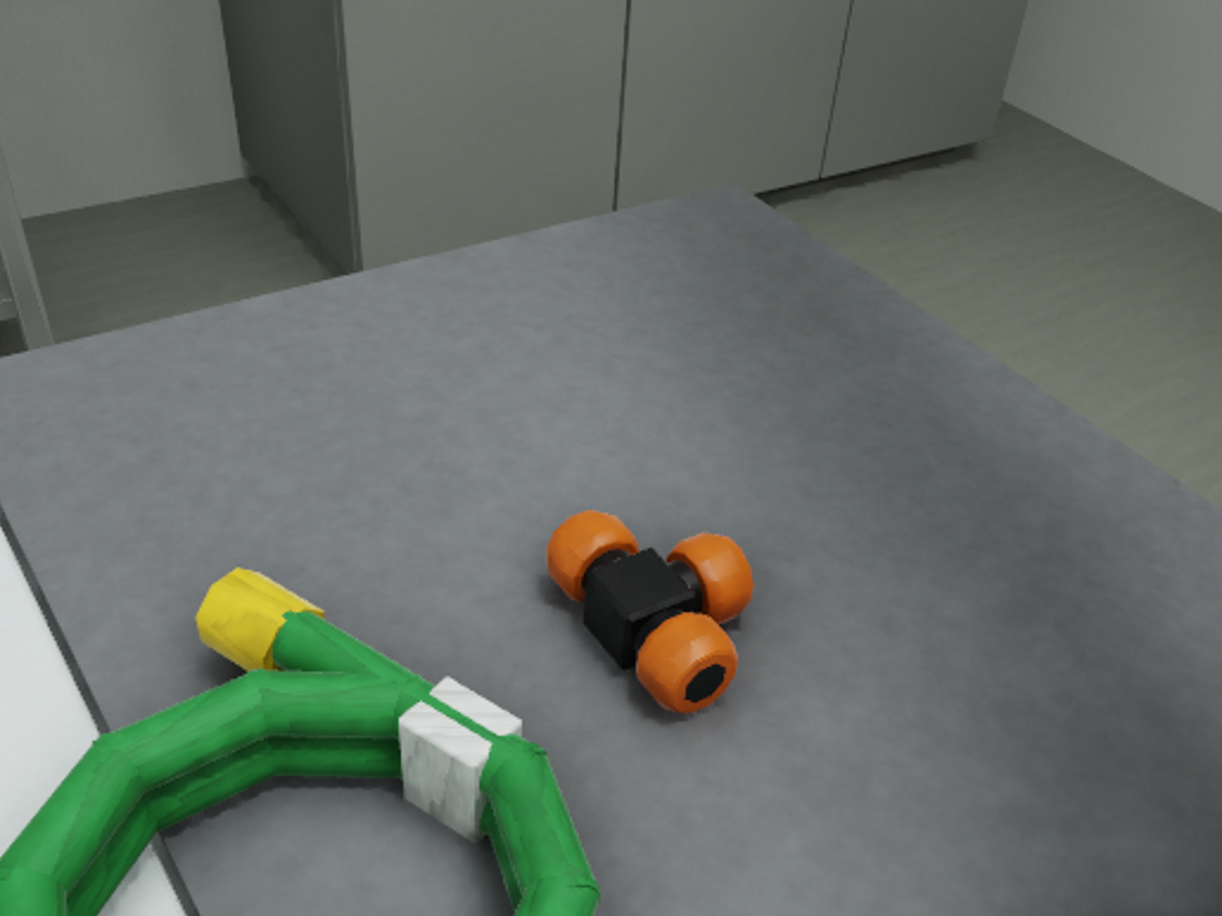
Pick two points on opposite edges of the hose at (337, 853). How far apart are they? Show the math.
Real size ≈ 8.3 cm
Opposite edges: (5, 853), (583, 853)
Size in the image = 583 − 5 = 578 px
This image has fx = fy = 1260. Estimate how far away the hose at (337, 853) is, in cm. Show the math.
Depth = focal length × real size ÷ size in the image = 1260 × 8.3 ÷ 578 = 18.1 cm
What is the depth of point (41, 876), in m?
0.18
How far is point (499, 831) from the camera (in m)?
0.20
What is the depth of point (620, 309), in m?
0.35
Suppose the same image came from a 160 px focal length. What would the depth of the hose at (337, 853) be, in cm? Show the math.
Depth = focal length × real size ÷ size in the image = 160 × 8.3 ÷ 578 = 2.3 cm
